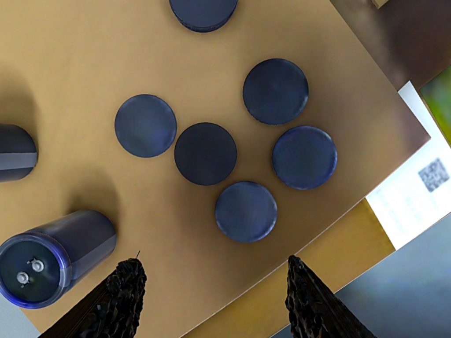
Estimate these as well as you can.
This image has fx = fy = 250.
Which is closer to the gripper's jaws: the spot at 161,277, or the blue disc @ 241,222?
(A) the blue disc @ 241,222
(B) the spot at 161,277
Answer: A
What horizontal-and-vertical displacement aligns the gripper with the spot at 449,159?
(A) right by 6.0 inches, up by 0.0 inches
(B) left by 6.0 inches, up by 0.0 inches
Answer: A
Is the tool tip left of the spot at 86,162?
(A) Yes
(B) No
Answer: B
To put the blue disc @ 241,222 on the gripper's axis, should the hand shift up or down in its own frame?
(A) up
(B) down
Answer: B
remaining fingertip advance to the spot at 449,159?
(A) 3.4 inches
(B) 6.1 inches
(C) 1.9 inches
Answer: A
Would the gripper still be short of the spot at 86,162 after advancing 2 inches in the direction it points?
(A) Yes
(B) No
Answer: A
